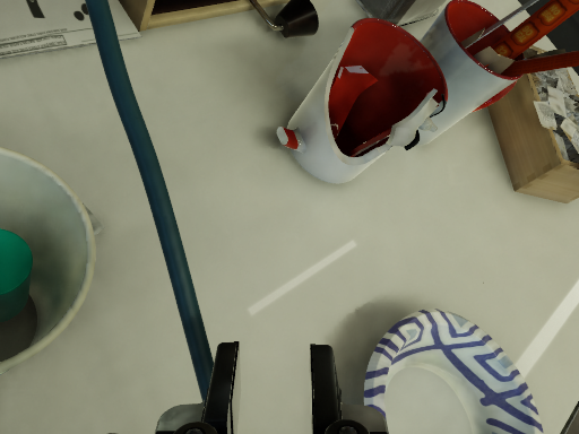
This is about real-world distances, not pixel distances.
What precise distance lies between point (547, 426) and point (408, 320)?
0.183 m

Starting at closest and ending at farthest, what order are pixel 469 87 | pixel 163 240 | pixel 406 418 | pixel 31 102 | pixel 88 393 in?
pixel 163 240
pixel 88 393
pixel 31 102
pixel 406 418
pixel 469 87

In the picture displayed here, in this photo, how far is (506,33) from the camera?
0.463 m

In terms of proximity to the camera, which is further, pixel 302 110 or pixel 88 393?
pixel 302 110

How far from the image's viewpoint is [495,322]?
45.1 centimetres

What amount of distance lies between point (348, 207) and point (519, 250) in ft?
0.679

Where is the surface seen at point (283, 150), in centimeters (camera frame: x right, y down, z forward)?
(-0.5, -5.6, 42.3)

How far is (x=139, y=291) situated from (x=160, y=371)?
5.1cm

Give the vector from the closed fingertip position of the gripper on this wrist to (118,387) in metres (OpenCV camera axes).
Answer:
(-0.093, 0.045, 0.114)

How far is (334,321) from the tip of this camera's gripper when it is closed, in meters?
0.206

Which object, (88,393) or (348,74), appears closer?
(88,393)

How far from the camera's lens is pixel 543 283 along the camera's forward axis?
50.8cm

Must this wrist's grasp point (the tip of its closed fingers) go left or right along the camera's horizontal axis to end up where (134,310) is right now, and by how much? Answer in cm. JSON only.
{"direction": "left", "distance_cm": 9.1}

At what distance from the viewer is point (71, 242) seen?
214 mm

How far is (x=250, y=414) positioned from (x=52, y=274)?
14.9 cm

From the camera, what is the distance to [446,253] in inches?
18.13

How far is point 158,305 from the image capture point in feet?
1.038

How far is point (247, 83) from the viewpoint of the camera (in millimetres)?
439

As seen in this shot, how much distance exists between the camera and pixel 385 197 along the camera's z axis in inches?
17.95

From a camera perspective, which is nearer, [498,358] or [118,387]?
[118,387]

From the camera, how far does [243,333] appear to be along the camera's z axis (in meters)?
0.334

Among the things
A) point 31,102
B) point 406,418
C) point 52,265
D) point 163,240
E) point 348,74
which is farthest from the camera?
point 348,74

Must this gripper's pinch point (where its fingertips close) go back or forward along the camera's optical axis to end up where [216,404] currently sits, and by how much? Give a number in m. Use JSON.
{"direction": "back", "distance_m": 0.032}

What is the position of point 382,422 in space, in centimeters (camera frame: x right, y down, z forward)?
(2.5, 5.6, 13.6)

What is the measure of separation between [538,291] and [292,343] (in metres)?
0.289

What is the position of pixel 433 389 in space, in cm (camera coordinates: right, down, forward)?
(11.0, 13.2, 38.5)

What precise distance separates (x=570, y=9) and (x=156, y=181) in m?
0.409
